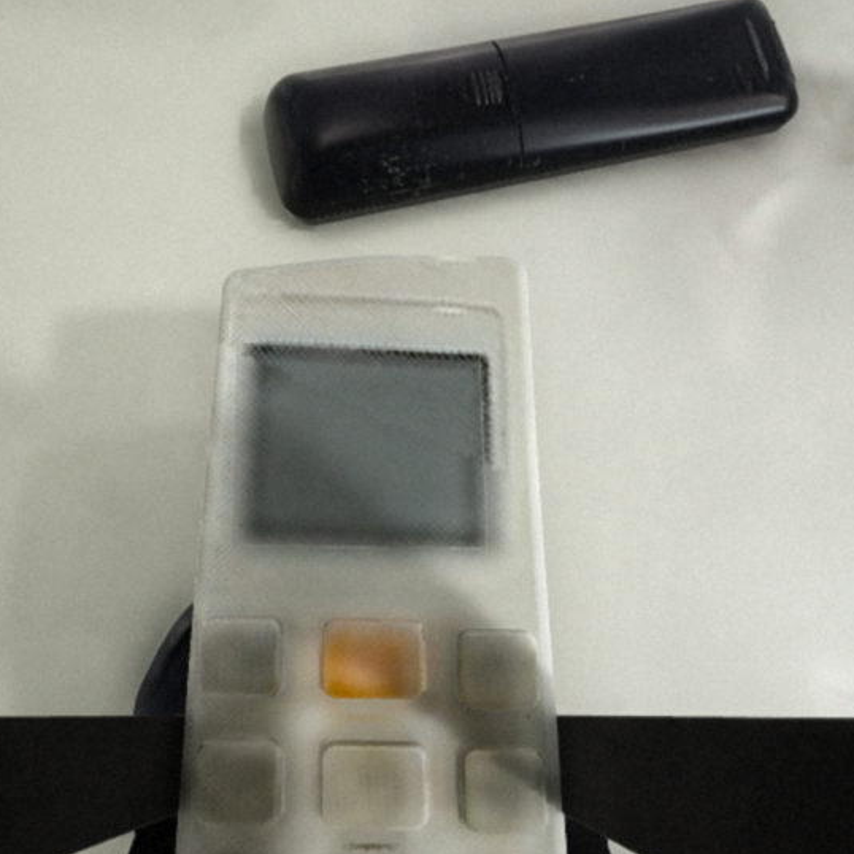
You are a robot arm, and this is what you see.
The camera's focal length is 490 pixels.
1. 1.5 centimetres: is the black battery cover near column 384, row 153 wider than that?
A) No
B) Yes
B
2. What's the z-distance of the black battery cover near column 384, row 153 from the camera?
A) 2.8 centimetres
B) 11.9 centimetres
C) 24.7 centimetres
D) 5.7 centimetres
B
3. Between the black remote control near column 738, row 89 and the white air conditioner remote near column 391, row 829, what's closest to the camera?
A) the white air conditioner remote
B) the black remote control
A
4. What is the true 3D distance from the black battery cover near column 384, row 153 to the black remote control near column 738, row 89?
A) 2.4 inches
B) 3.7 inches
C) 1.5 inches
B
